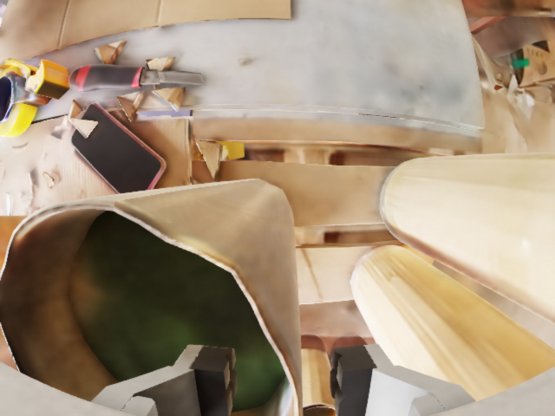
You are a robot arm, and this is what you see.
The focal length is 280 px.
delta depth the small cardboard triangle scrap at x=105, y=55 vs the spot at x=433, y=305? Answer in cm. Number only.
11.5

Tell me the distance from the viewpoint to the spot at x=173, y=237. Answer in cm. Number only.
5.7

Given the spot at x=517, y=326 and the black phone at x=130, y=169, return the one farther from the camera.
black phone at x=130, y=169

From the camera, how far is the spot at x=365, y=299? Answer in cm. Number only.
32.4

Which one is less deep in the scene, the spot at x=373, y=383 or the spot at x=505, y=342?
spot at x=373, y=383

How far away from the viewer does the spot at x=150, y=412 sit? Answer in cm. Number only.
4.3

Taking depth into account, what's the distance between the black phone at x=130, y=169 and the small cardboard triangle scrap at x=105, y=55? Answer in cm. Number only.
19.0

